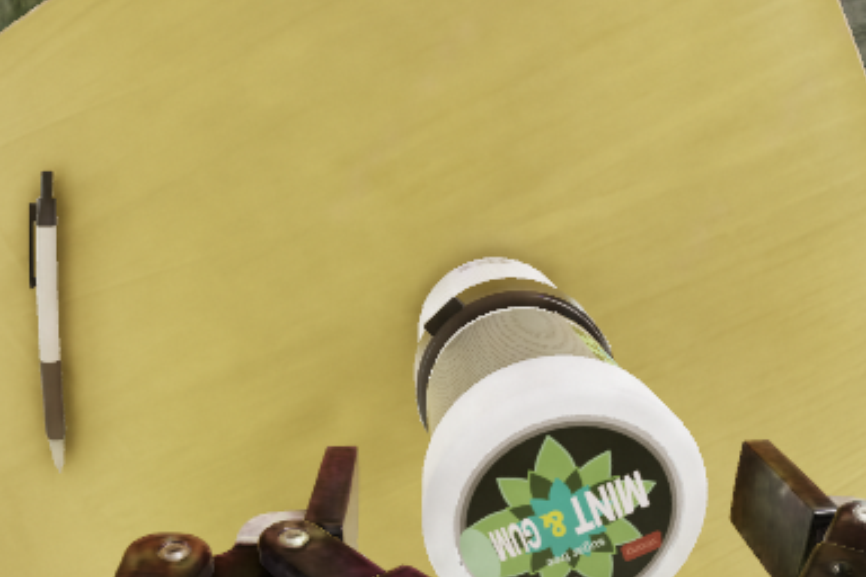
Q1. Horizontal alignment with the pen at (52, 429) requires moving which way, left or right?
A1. Left

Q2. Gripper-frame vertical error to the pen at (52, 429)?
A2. Down 4.8 cm

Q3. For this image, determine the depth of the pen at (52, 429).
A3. 29.6 cm

